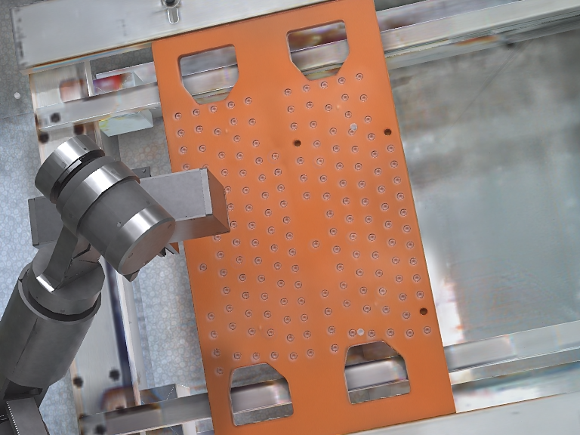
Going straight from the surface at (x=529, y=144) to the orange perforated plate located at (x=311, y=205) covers 0.29 m.
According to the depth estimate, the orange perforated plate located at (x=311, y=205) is 1.41 m from the camera.
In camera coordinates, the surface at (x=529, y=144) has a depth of 1.55 m.
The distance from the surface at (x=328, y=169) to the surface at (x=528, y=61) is 0.31 m.
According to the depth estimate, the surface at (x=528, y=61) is 1.57 m from the camera.
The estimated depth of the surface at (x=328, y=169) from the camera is 1.42 m.
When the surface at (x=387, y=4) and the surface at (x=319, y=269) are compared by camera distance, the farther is the surface at (x=387, y=4).
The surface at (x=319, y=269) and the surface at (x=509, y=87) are 0.34 m apart.
